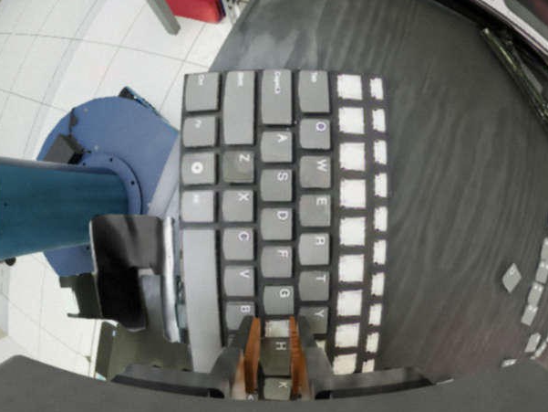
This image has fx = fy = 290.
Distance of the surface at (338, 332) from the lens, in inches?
Roughly 5.6 in.
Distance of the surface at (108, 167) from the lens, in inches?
Roughly 24.3 in.
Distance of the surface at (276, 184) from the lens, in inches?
Roughly 5.5 in.
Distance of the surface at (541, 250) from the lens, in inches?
Roughly 5.5 in.
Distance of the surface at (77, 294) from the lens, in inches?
Roughly 5.8 in.
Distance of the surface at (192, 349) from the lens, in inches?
Roughly 5.6 in.
